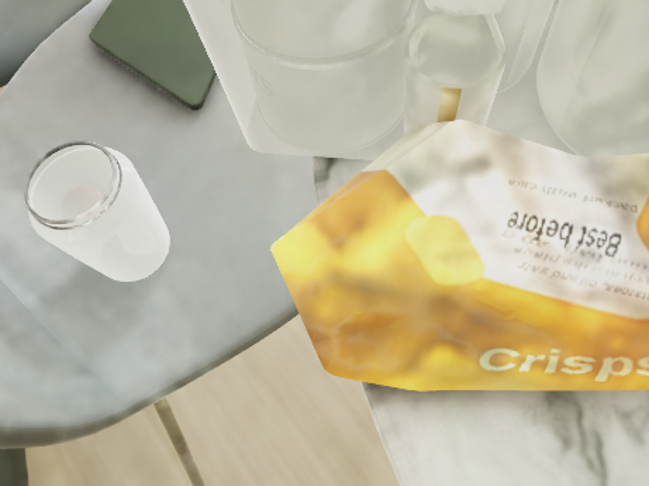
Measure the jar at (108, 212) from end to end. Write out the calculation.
True size ≈ 14.7 cm
Edge pixels: (33, 166), (168, 248)
Apparent size = √((168 − 33)² + (248 − 166)²) = 158 px
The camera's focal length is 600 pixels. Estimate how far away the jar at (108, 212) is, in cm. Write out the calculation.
Depth = focal length × true size ÷ apparent size = 600 × 14.7 ÷ 158 = 55.8 cm
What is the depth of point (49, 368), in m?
0.500
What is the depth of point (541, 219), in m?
0.212
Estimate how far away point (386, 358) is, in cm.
23.8
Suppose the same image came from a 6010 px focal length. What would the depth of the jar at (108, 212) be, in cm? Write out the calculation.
Depth = focal length × true size ÷ apparent size = 6010 × 14.7 ÷ 158 = 559.2 cm
